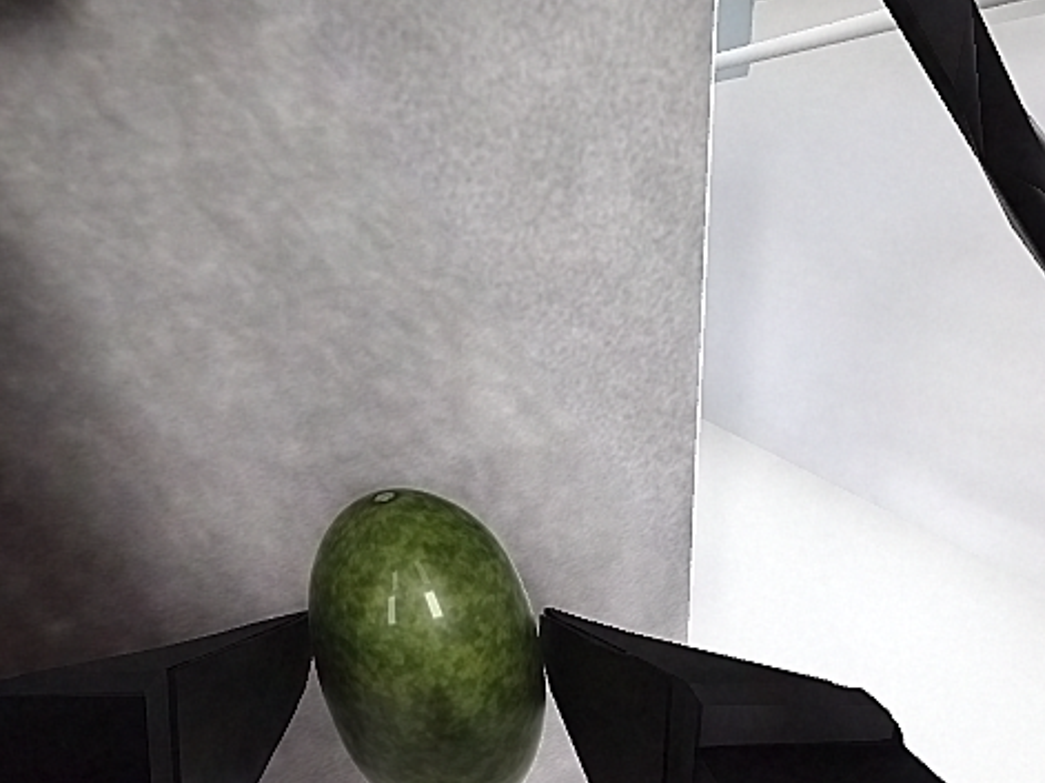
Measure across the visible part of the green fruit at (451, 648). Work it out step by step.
Actual span ≈ 5.2 cm
Endpoints: (319, 682), (536, 627)
Span in pixels = sqrt((536 - 319)^2 + (682 - 627)^2) = 224 px
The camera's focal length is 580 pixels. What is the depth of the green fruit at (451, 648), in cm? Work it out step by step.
Depth = focal length * actual span / span in pixels = 580 * 5.2 / 224 = 13.5 cm
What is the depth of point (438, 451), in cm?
18.8
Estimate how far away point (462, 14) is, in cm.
14.6
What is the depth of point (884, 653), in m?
0.576
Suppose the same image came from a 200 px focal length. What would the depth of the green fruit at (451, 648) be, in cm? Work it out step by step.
Depth = focal length * actual span / span in pixels = 200 * 5.2 / 224 = 4.6 cm
